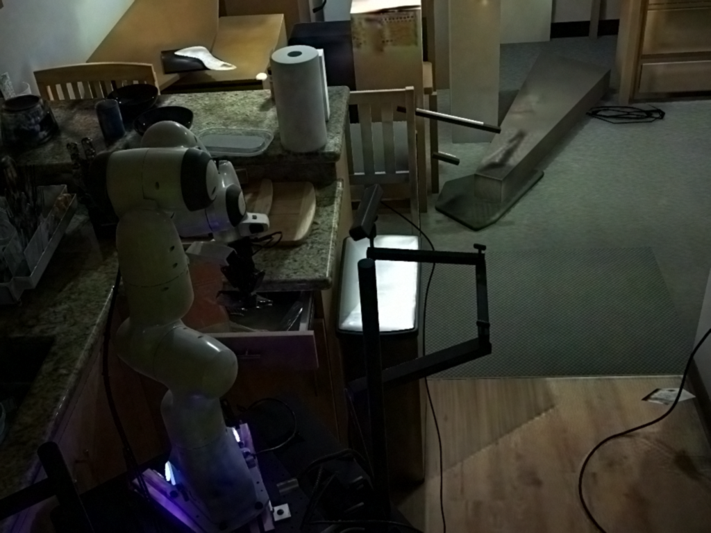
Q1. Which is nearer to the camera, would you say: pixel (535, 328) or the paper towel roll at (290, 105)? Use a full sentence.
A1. Comparing pixel (535, 328) with the paper towel roll at (290, 105), the nearer to the camera is the paper towel roll at (290, 105).

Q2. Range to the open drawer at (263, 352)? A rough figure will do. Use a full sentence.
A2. The open drawer at (263, 352) is at a depth of 2.1 meters.

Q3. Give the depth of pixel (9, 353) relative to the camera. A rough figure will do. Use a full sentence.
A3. The depth at pixel (9, 353) is 2.1 meters.

